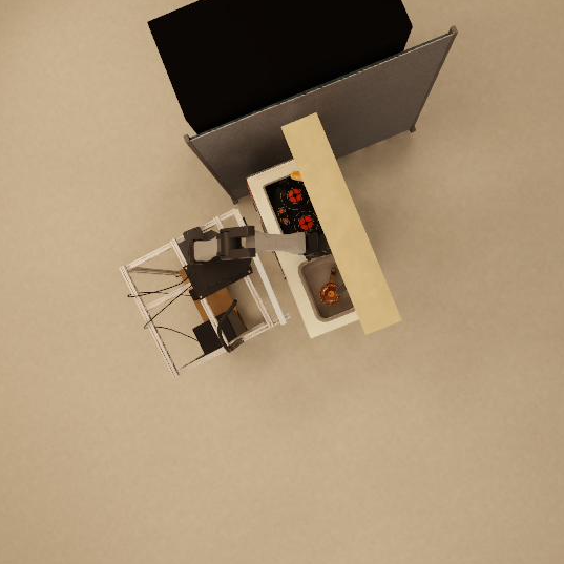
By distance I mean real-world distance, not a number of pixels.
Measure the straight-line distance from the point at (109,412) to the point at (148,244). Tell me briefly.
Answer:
approx 92 centimetres
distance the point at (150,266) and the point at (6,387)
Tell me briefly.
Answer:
Looks like 101 centimetres.
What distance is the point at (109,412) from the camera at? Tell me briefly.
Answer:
Estimated at 245 centimetres.
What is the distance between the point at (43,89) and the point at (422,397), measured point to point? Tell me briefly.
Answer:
265 centimetres or so.
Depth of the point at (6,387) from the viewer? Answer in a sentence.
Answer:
I'd estimate 249 centimetres.
